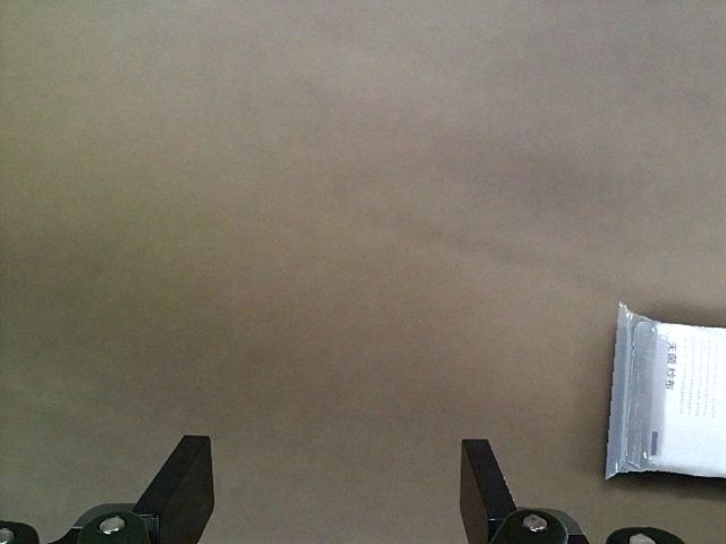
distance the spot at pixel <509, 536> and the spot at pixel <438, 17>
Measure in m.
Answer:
I get 0.32 m.
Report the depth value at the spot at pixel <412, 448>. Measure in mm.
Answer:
It's roughly 324 mm from the lens.
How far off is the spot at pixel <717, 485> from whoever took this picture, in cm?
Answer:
It's about 32 cm away.
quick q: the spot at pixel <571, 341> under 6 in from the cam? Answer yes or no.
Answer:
No
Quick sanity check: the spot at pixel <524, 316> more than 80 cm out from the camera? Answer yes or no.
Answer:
No
